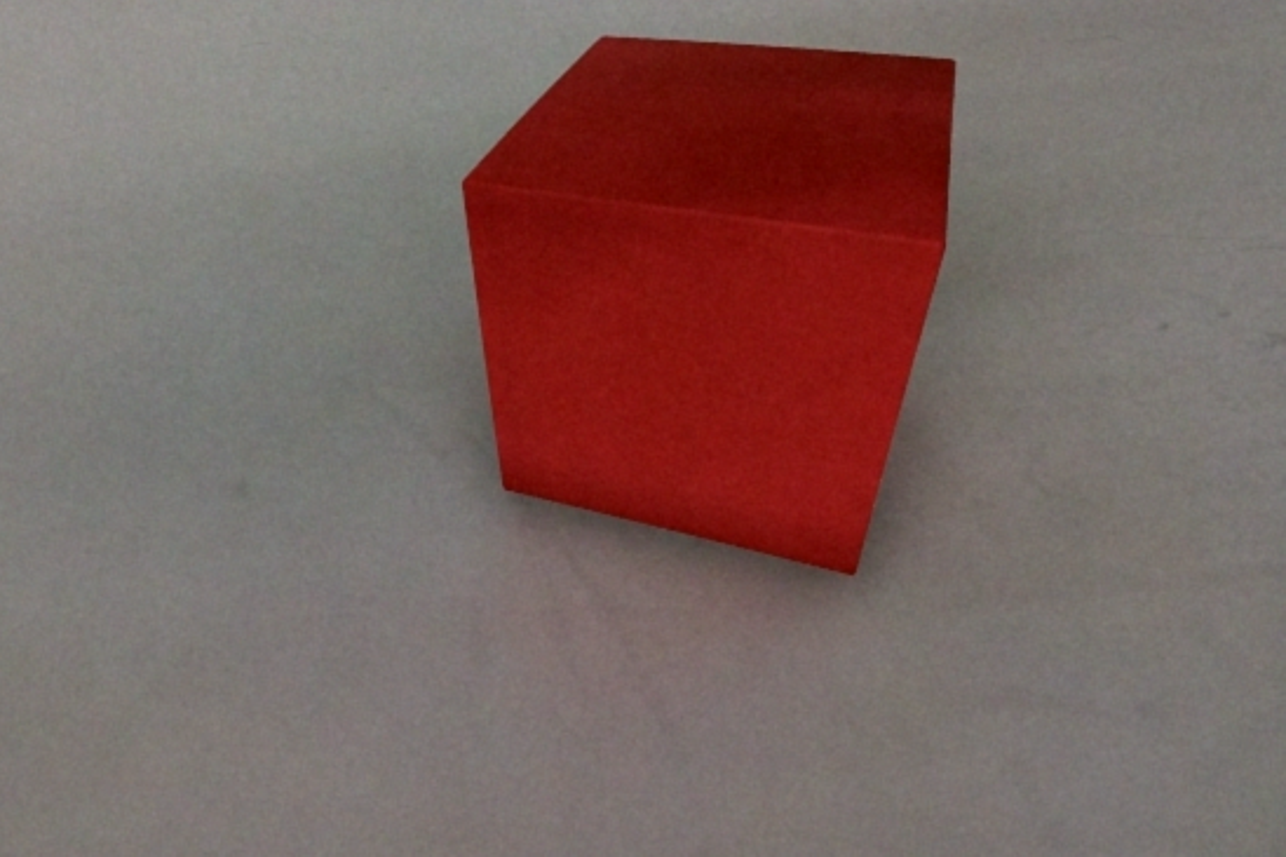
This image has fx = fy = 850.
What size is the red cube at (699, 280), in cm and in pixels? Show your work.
Physical span ≈ 6.8 cm
Opposite edges: (680, 532), (717, 42)
Span in the image = √((717 - 680)² + (532 - 42)²) = 491 px
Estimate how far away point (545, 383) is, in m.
0.109
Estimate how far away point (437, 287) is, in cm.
17.1
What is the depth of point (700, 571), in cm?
11.4
